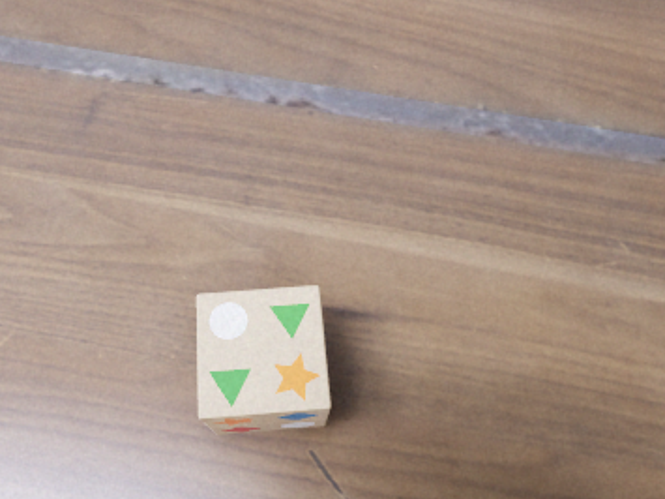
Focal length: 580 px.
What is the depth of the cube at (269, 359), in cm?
21.8
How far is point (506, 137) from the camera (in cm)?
31.4
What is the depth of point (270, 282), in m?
0.283
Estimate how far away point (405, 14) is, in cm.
34.5
